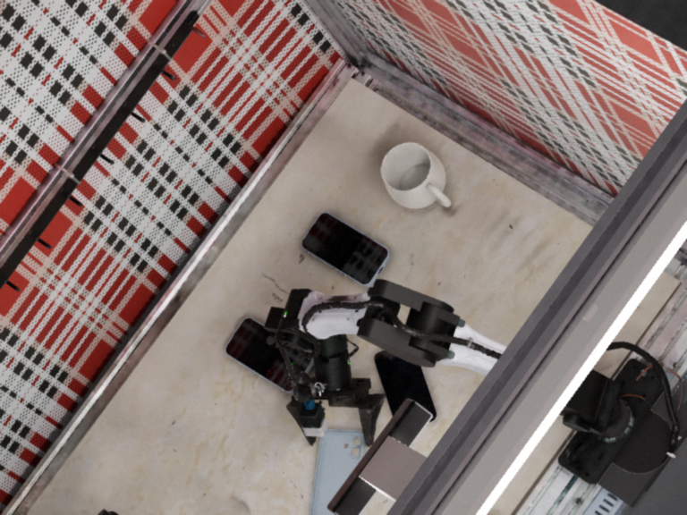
Operator: Find the distance between the white cup at (427,175) and the camera. Measure in metres. Tell me briefly.
Robot: Roughly 4.22m from the viewpoint.
Operator: Let me know the depth of the point at (55,56). Measure in metres. Tell me briefly.
Robot: Roughly 3.79m from the viewpoint.
Operator: How far into the scene is the black phone at (349,253), counting from the camera (metres)? Tell me briefly.
Robot: Roughly 4.21m from the viewpoint.
Operator: i need the depth for the point at (394,158)
Measure in metres. Tell me briefly.
Robot: 4.20m from the camera.
Operator: Give me the range from the camera to the point at (82,343). Measure in metres. Answer in a sentence.
Robot: The depth is 4.29m.
Operator: Report the depth value at the point at (336,341). Measure in metres. Tell me briefly.
Robot: 4.01m.
